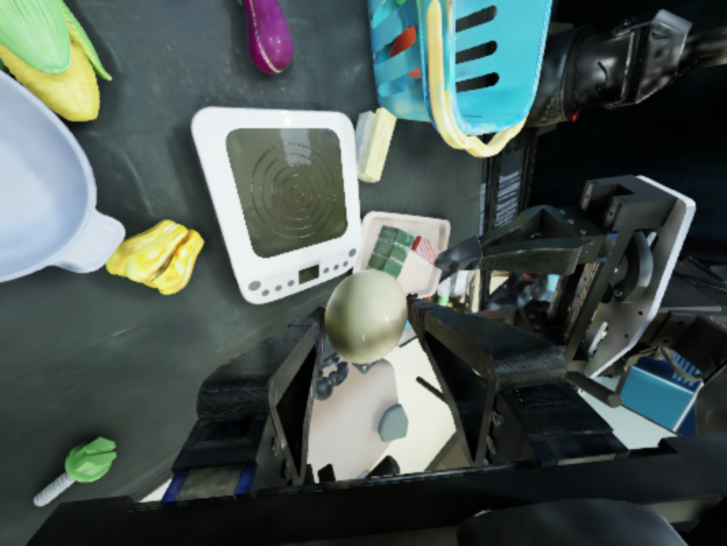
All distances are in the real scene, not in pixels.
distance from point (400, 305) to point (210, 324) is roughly 9 inches
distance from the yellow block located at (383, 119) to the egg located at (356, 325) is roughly 11 inches
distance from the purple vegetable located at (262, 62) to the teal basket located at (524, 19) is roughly 12 inches
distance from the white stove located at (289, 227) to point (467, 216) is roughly 16 inches
